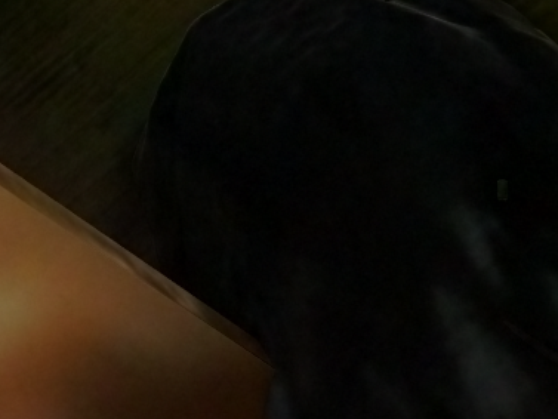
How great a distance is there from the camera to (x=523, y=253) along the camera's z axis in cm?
90.1

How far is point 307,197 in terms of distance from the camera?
951 mm

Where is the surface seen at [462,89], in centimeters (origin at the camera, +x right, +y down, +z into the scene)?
(13.7, -9.0, 93.8)

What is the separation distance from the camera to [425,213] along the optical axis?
2.982ft

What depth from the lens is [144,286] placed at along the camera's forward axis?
0.882m

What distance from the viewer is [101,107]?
4.505 ft

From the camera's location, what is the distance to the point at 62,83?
4.689ft

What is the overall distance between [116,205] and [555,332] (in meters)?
0.542

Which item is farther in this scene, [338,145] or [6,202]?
[338,145]

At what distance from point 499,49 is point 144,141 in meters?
0.369

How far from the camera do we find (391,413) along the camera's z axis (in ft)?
3.067

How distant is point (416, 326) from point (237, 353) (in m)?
0.150

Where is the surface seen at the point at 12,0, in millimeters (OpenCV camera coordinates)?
(-339, -266, 1561)

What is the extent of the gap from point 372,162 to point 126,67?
535 mm

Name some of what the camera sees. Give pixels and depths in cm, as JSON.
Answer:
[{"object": "rucksack", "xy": [498, 184], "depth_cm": 90.1}]

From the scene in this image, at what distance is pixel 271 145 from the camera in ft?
3.243

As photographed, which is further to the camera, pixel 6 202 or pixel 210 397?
pixel 210 397
